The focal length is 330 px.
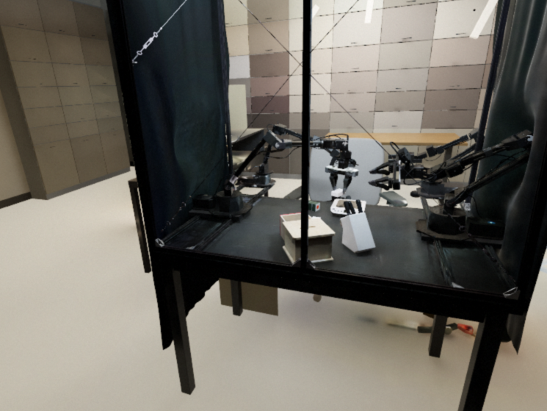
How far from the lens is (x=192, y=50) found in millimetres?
1500

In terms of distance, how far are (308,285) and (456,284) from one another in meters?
0.445

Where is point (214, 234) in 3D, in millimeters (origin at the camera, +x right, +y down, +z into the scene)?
(-256, 122, 1390)

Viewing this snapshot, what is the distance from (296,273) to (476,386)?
65.7 centimetres

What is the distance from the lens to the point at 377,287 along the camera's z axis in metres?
1.051

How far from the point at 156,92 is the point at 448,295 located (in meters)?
1.197

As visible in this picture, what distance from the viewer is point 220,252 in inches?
49.95

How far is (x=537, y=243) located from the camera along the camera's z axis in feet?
3.013

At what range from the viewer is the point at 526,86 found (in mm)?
1134

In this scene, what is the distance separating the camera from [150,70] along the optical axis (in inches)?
47.42

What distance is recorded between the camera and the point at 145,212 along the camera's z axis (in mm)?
1244

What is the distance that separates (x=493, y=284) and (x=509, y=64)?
800 mm

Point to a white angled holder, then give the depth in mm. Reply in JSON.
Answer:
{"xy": [357, 242], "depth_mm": 1223}

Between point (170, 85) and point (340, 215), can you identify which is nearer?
point (170, 85)

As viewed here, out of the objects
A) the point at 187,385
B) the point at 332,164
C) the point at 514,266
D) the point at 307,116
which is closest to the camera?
the point at 307,116

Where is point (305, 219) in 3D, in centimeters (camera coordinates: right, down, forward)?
(9.5, 4.5, 105.6)

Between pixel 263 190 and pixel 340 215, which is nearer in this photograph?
pixel 340 215

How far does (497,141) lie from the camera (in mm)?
1358
